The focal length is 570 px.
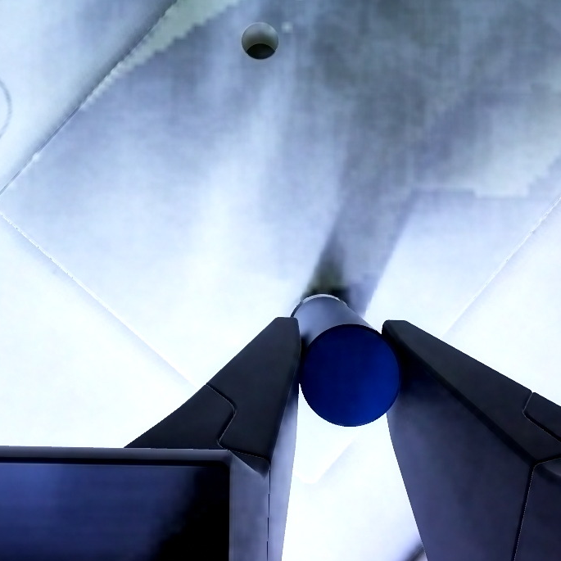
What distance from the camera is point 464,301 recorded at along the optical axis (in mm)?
143

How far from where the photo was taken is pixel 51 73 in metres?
0.151

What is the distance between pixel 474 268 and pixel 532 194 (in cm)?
2.4

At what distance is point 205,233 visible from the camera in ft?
0.462

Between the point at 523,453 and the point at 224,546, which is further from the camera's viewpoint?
the point at 523,453

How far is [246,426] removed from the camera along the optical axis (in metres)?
0.062

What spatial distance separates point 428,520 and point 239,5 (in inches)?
4.73

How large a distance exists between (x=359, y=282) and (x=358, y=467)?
52mm

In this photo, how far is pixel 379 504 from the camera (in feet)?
0.522

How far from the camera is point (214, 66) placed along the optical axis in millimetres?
139

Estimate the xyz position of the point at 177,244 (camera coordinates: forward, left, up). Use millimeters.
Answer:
(141, 25, 9)

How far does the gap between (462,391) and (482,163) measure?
0.085 m

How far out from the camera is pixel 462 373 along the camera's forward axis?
0.260ft

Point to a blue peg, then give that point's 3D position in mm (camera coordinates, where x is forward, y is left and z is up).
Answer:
(357, 378), at (90, -12, -15)

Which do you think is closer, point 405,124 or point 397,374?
point 397,374

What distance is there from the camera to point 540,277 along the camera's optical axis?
0.157 metres

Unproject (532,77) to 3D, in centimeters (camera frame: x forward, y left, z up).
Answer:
(14.1, -6.4, 5.2)

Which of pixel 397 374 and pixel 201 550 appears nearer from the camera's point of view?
pixel 201 550
